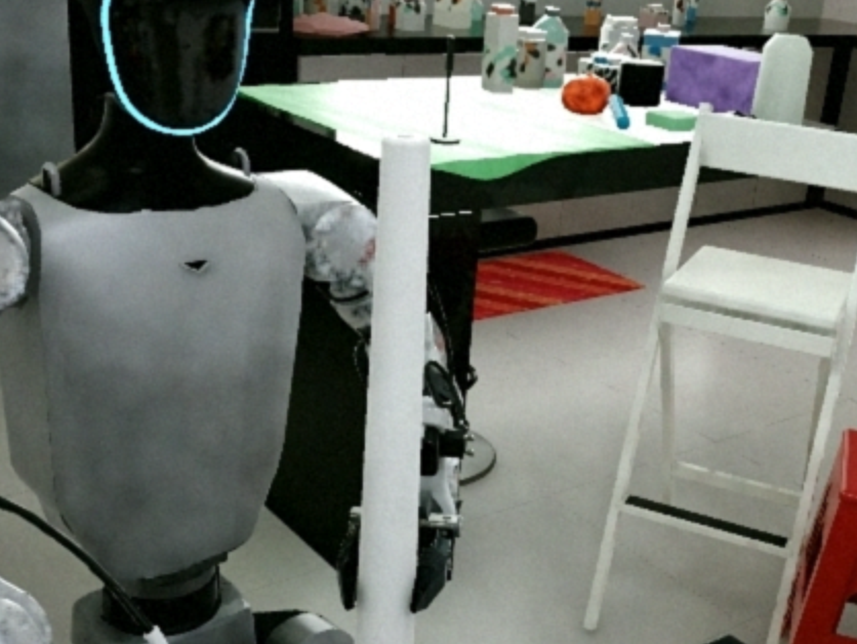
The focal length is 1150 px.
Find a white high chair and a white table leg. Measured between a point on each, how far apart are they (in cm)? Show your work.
White high chair: at (741, 308), depth ≈ 208.1 cm
White table leg: at (396, 333), depth ≈ 67.4 cm
Gap across the image ≈ 51.9 cm
Depth gap = 208.1 - 67.4 = 140.7 cm
Total distance = √(gap across the image² + depth gap²) = √(51.9² + 140.7²) = 150.0 cm
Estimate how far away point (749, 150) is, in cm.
215.0
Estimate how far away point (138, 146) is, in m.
0.788
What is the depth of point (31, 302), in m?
0.756
